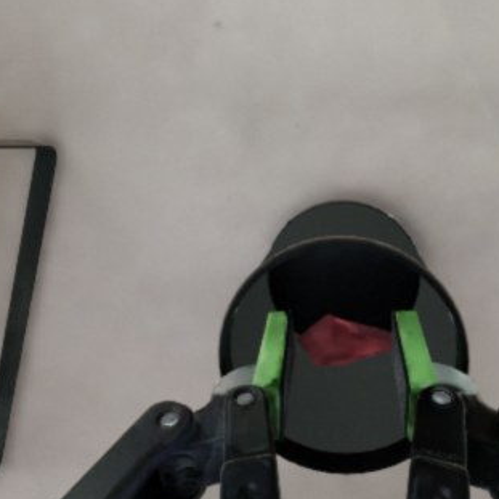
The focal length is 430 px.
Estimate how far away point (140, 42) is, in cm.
21.8
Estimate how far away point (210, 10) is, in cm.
21.3
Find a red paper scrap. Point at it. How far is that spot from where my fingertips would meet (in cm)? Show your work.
Where the fingertips would meet: pixel (343, 335), depth ≈ 15.9 cm
Red paper scrap: pixel (352, 347), depth ≈ 16.4 cm
Ahead = object depth - fingertip depth = 16.4 - 15.9 = 0.5 cm
Right of the fingertips ≈ 0.4 cm
Down from the fingertips ≈ 0.6 cm
Total distance = √(ahead² + right² + down²) = √(0.5² + 0.4² + 0.6²) = 0.9 cm
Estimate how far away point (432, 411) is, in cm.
10.7
